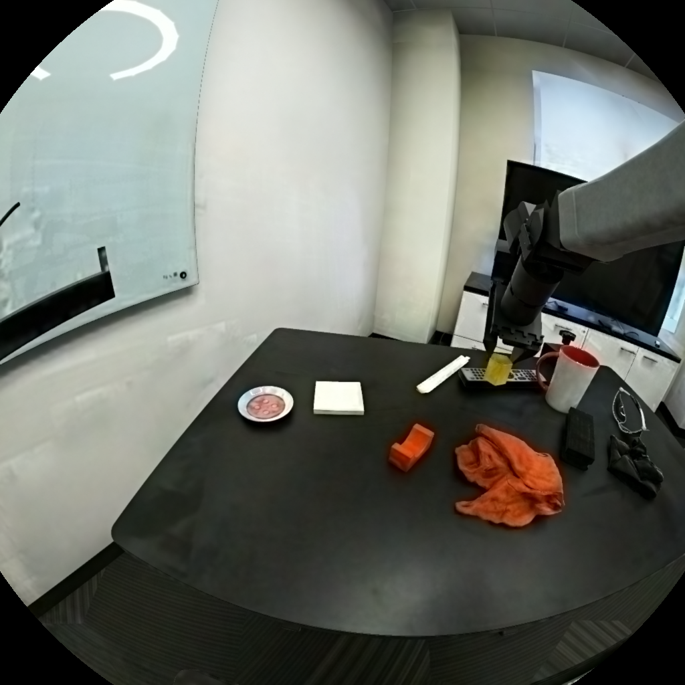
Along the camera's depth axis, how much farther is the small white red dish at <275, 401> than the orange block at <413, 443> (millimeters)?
Relative to the orange block at <413, 443>, the small white red dish at <275, 401> is further back by 83mm.

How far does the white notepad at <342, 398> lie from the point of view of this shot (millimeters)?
The estimated depth of the white notepad at <342, 398> from the camera is 450mm.

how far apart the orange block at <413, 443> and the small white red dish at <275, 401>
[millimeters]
Measured in 3D, the distance from the orange block at <413, 443> to the small white red dish at <275, 401> is 223mm.

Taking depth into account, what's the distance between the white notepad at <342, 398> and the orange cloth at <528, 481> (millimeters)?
The white notepad at <342, 398> and the orange cloth at <528, 481> are 304mm apart.

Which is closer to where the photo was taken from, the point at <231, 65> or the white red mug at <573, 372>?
Comparing how far the point at <231, 65> and the white red mug at <573, 372> are from the camera, the nearer is the white red mug at <573, 372>.

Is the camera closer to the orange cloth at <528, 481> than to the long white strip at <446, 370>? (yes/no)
yes

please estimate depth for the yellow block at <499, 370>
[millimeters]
Relative to the camera, the yellow block at <499, 370> sits at a depth of 398mm.

